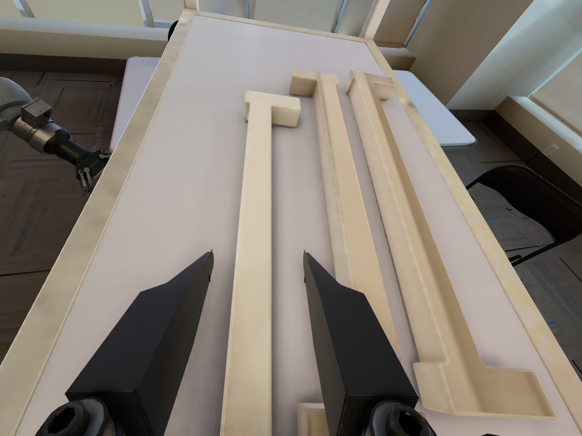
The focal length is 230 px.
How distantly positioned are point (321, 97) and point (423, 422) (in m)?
0.199

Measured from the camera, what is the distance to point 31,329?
0.269 ft

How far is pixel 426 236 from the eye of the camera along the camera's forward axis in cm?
13.1

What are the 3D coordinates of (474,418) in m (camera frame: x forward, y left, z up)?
(0.106, -0.076, -0.085)

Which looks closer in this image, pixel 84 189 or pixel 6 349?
pixel 84 189

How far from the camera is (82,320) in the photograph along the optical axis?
0.088m

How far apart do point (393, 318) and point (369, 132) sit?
0.131m

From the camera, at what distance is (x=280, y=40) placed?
0.278 metres

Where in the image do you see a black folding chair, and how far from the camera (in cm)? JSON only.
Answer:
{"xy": [544, 200], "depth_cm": 122.4}

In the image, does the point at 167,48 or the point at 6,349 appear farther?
the point at 6,349

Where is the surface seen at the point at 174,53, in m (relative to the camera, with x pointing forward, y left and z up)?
(0.215, 0.116, 0.162)

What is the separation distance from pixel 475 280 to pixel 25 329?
0.726ft

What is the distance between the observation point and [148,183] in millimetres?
131

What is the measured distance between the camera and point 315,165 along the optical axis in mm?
170

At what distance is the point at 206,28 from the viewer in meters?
0.259

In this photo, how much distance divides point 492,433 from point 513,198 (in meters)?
1.577

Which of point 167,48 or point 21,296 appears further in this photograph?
point 21,296

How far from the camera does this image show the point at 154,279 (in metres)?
0.104
